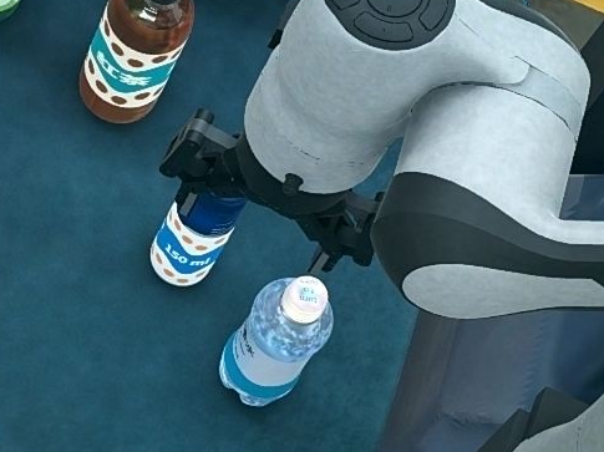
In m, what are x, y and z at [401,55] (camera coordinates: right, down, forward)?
(0.054, -0.093, 1.522)

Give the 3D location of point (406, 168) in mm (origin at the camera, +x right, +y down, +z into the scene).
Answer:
(58, -32, 1561)

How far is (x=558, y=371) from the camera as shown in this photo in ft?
7.705

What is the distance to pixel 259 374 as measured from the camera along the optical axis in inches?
81.34

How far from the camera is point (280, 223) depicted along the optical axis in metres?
2.191

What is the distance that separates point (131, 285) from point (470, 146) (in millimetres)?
641

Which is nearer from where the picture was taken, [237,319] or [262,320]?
[262,320]

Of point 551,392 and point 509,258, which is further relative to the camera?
point 551,392

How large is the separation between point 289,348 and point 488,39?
0.508 metres

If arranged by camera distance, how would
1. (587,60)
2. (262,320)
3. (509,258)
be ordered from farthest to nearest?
1. (587,60)
2. (262,320)
3. (509,258)

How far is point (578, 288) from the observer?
1537 mm

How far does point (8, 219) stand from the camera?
2.134 metres

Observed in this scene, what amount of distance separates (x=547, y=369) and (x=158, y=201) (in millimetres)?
400

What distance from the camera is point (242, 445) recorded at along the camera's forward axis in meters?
2.110

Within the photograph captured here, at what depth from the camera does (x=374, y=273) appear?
2195 millimetres

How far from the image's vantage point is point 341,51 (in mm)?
1531

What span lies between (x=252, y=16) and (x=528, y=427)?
1.316 feet

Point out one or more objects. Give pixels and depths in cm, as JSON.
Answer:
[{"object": "brown tea bottle", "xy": [116, 91], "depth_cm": 213.2}, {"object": "clear water bottle", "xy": [267, 353], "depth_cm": 202.8}]
